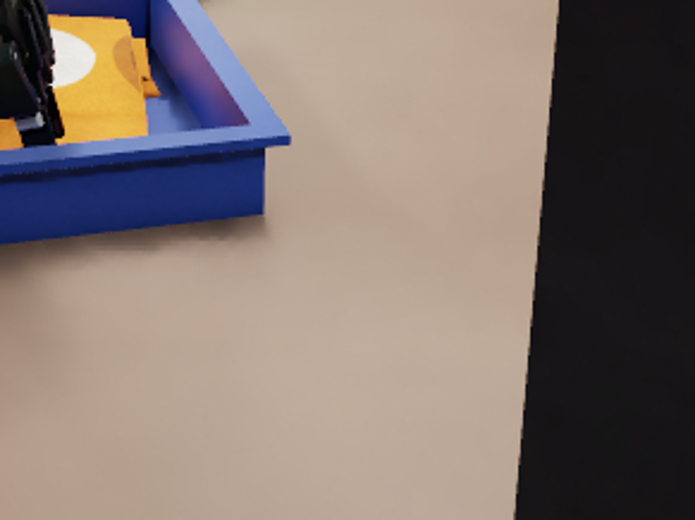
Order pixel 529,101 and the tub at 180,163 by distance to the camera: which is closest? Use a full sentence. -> Of pixel 529,101 and the tub at 180,163, the lower depth value goes to the tub at 180,163.
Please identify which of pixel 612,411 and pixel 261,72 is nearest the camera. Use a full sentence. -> Between pixel 612,411 and pixel 261,72, the one that comes first in depth is pixel 612,411.
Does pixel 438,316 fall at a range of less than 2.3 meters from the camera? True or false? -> true
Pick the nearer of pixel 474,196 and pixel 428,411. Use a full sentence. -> Measured from the camera, the closer of pixel 474,196 and pixel 428,411 is pixel 428,411.
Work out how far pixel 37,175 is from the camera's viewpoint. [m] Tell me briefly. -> Pixel 37,175 lies at roughly 1.39 meters from the camera.
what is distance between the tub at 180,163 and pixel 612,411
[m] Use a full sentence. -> The distance from the tub at 180,163 to pixel 612,411 is 0.74 meters.
